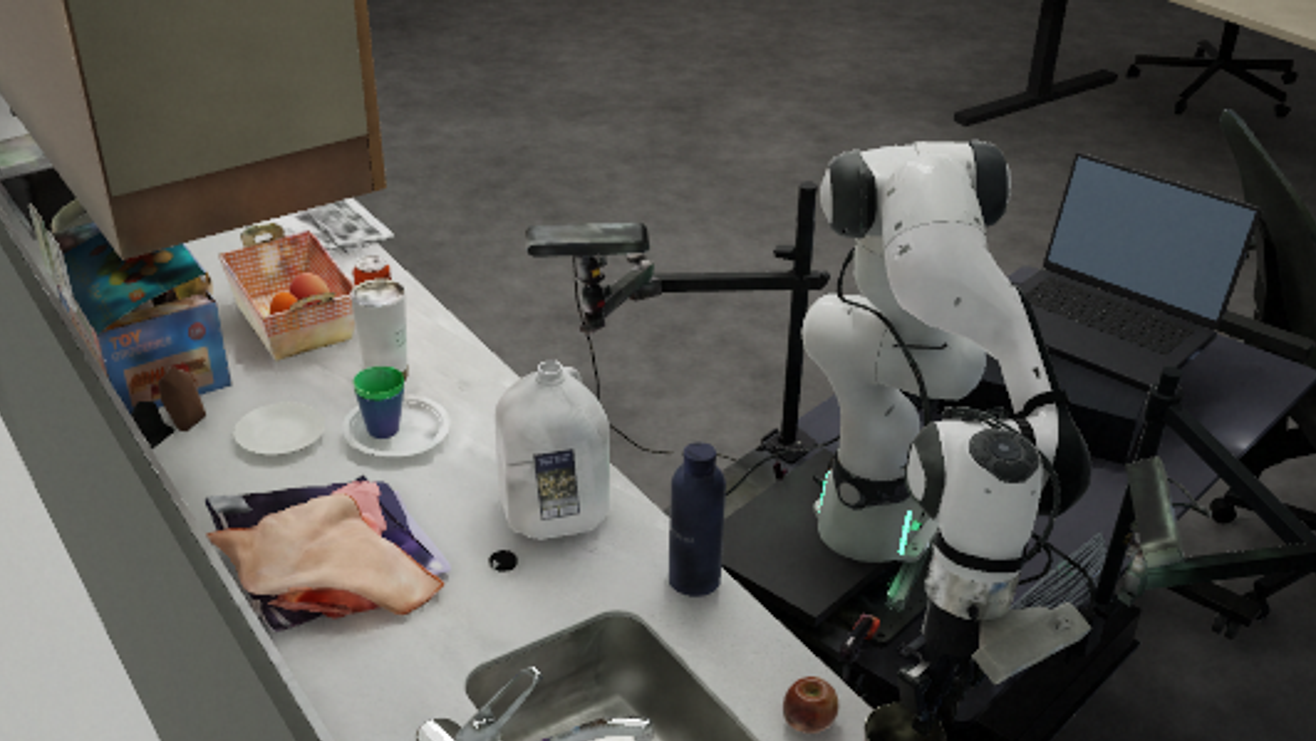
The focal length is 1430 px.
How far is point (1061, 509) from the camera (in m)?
1.47
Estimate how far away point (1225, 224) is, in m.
2.44
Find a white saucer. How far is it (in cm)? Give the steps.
Location: (261, 434)
Opposite edges: (234, 436), (324, 421)
Apparent size = sqrt((324 - 234)^2 + (436 - 421)^2) = 91 px
Physical size ≈ 14.2 cm
Depth = focal length * physical size / apparent size = 1430 * 14.2 / 91 = 223.1 cm
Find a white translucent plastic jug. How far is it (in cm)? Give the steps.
Location: (543, 459)
Opposite edges: (552, 361), (552, 537)
Apparent size = 537 - 361 = 176 px
Physical size ≈ 25.1 cm
Depth = focal length * physical size / apparent size = 1430 * 25.1 / 176 = 203.9 cm
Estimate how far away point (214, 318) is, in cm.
232.1
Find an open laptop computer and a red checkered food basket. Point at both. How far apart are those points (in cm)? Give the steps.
Open laptop computer: pixel (1114, 231), depth ≈ 258.1 cm
Red checkered food basket: pixel (301, 328), depth ≈ 243.9 cm
Offset in the image plane ≈ 144.8 cm
Depth offset = 258.1 - 243.9 = 14.2 cm
Total distance = sqrt(offset in the image plane^2 + depth offset^2) = sqrt(144.8^2 + 14.2^2) = 145.5 cm
